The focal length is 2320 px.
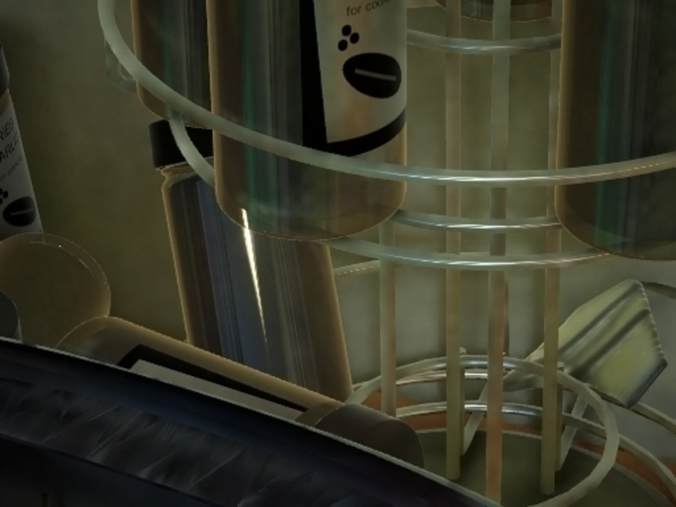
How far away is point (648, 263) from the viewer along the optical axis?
656mm

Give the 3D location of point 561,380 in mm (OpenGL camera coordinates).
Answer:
(60, -34, -622)

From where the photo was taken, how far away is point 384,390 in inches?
22.19

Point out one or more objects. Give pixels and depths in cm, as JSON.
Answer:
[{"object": "wire spice jar carousel", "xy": [597, 349], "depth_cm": 63.4}]

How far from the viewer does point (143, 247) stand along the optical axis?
28.98 inches

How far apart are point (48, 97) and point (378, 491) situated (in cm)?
39.4

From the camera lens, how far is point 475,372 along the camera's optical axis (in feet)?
2.226

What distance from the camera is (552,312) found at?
60.9 centimetres

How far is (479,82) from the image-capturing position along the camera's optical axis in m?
0.651

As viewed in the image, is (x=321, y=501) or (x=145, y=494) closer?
(x=321, y=501)

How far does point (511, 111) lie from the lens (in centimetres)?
65.1

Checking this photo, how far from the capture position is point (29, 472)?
0.388 metres

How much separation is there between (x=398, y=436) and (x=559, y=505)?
0.058 m

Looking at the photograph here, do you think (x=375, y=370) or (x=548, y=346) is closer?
(x=548, y=346)

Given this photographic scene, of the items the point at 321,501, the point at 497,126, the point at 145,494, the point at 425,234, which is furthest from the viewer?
the point at 425,234

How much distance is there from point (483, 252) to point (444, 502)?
0.335 metres

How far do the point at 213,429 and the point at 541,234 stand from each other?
0.315 m

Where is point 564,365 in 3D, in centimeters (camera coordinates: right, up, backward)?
(6.2, -3.1, -64.0)
